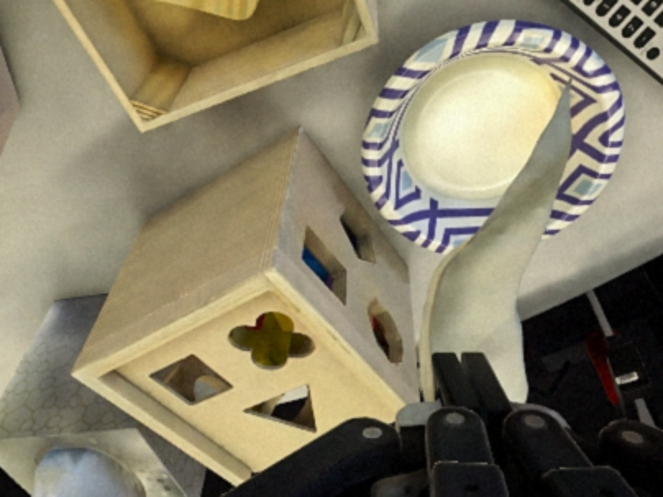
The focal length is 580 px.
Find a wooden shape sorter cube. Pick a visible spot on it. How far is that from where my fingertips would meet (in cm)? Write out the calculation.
Where the fingertips would meet: at (455, 380), depth ≈ 16.9 cm
Wooden shape sorter cube: at (171, 268), depth ≈ 32.7 cm
Ahead = object depth − fingertip depth = 32.7 − 16.9 = 15.8 cm
Right of the fingertips ≈ -13.2 cm
Down from the fingertips ≈ -3.6 cm
Straight-line distance = √(ahead² + right² + down²) = √(15.8² + (-13.2)² + (-3.6)²) = 20.9 cm
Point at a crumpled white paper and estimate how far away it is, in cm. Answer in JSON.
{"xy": [481, 268], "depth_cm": 17.1}
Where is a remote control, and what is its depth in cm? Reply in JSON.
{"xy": [621, 0], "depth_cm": 29.4}
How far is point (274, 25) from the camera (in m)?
0.32
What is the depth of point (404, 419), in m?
0.13
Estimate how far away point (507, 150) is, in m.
0.37
